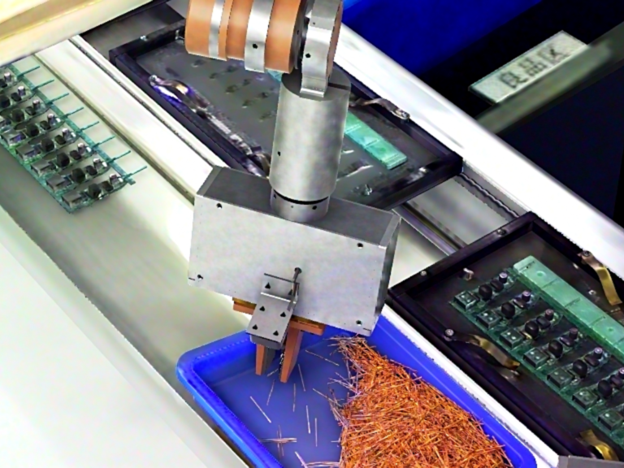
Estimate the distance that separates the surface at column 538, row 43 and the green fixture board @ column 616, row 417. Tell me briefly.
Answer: About 0.89 meters, straight-line.
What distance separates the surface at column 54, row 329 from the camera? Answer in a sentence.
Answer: It's roughly 1.48 meters from the lens.
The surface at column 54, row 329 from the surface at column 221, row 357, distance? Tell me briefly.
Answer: Best guess: 0.31 meters.
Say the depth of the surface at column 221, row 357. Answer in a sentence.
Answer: Its depth is about 1.22 meters.
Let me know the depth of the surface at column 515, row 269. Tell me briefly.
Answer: Somewhere near 1.36 meters.
